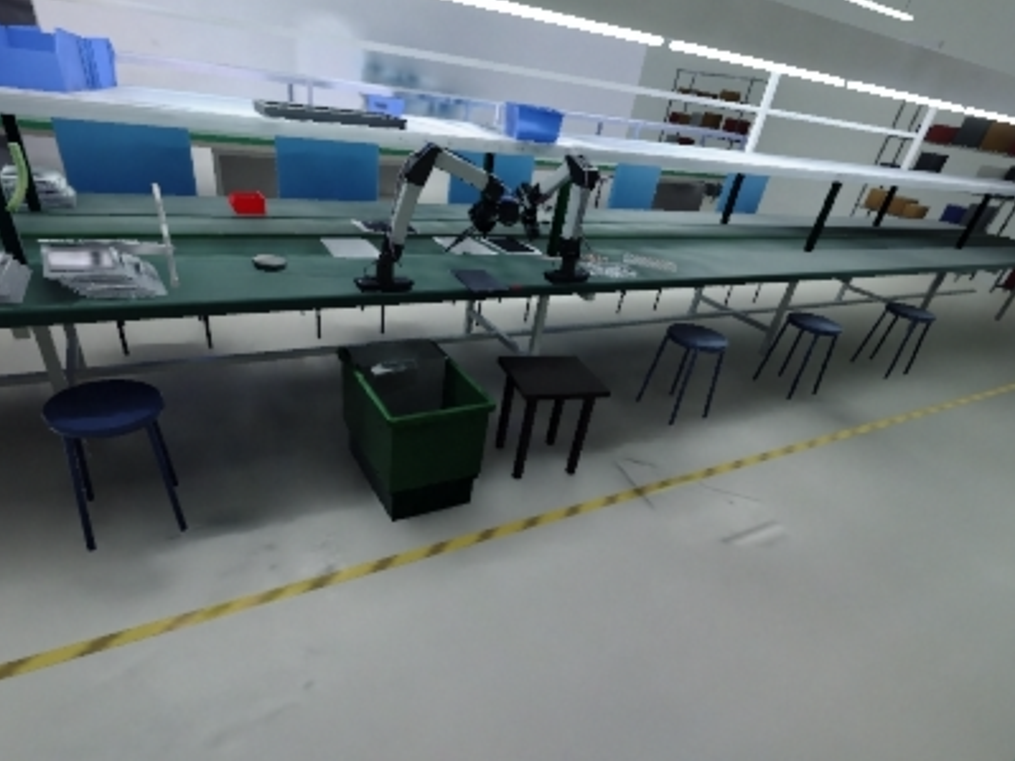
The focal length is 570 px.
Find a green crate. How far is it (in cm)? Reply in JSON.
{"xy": [448, 454], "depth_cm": 200.6}
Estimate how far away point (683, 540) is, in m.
2.210
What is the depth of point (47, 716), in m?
1.353
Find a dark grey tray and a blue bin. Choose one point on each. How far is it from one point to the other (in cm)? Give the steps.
Dark grey tray: pixel (278, 113), depth ≈ 185.2 cm
Blue bin: pixel (16, 67), depth ≈ 159.0 cm
Gap across the image ≈ 63.8 cm
Depth gap = 185.2 - 159.0 = 26.2 cm
Straight-line distance = √(gap across the image² + depth gap²) = √(63.8² + 26.2²) = 69.0 cm
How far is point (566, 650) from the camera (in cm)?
171.2
